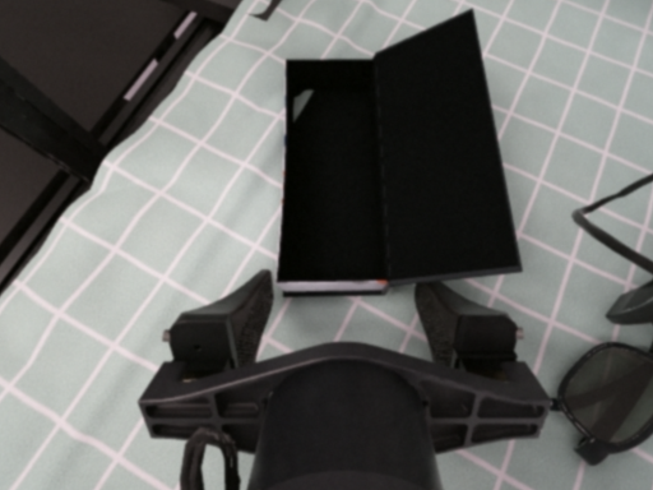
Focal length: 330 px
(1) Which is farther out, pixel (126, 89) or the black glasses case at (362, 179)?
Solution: Pixel (126, 89)
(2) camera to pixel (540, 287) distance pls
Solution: Approximately 21.2 centimetres
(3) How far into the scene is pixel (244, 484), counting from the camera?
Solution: Approximately 18.7 centimetres
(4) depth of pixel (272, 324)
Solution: Approximately 21.2 centimetres
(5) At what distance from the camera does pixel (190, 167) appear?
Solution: Approximately 24.2 centimetres
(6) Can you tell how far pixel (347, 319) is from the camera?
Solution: Approximately 21.1 centimetres
